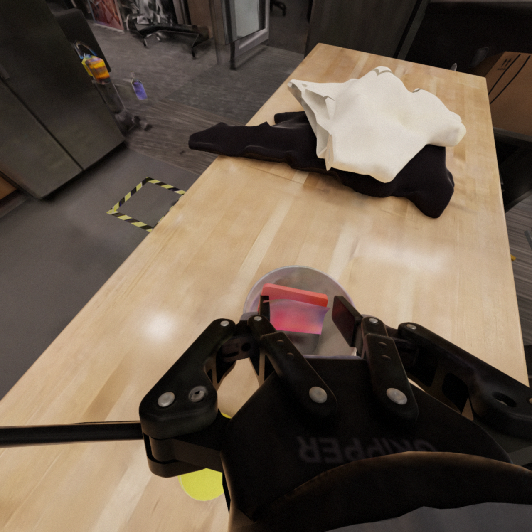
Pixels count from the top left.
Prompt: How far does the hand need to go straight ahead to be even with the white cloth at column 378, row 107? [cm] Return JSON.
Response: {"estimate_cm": 24.3}

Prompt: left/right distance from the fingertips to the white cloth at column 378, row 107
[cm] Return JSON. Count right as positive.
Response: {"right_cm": 16.4}

